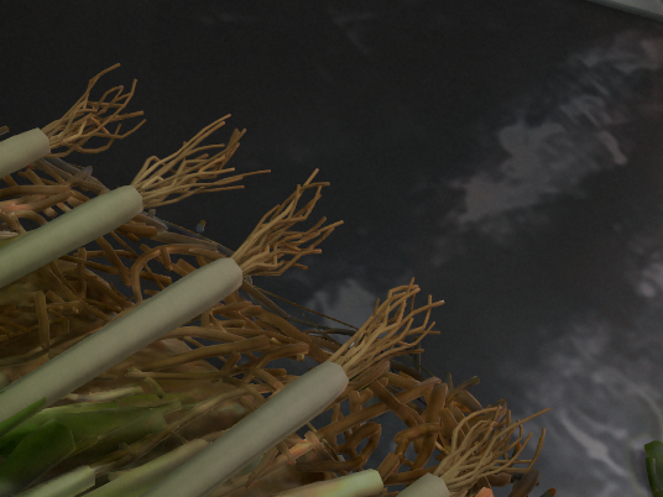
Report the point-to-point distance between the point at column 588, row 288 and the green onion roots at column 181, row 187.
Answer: 208 mm
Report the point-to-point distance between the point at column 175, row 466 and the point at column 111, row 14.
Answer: 306 mm
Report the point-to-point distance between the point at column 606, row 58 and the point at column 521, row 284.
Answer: 152 mm
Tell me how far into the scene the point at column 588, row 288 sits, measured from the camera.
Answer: 434 mm
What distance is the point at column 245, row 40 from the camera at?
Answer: 507 mm
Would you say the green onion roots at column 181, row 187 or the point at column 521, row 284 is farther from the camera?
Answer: The point at column 521, row 284
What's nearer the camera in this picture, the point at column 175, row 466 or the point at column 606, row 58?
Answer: The point at column 175, row 466
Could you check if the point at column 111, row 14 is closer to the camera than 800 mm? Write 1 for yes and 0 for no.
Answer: 1
